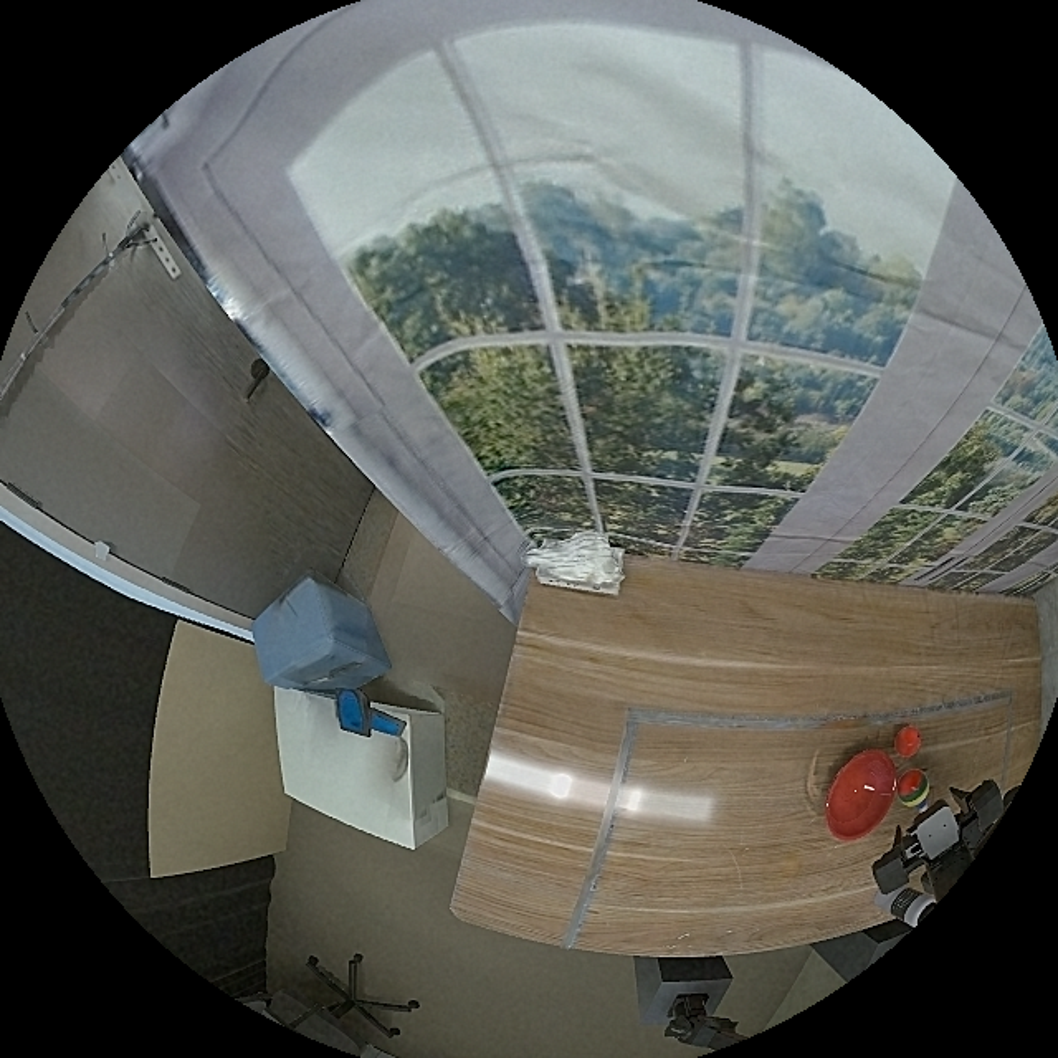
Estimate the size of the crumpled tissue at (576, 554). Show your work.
True size ~ 14.4 cm
Edges: (527, 552), (613, 557)
Size in pixels = sqrt((613 - 527)**2 + (557 - 552)**2) = 86 px
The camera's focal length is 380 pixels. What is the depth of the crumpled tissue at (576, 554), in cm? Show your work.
Depth = focal length * true size / size in pixels = 380 * 14.4 / 86 = 63.6 cm
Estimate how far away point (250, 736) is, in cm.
112.0
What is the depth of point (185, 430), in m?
0.872
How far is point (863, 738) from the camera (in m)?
0.423
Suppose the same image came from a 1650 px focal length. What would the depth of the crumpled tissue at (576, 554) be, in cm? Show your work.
Depth = focal length * true size / size in pixels = 1650 * 14.4 / 86 = 276.3 cm
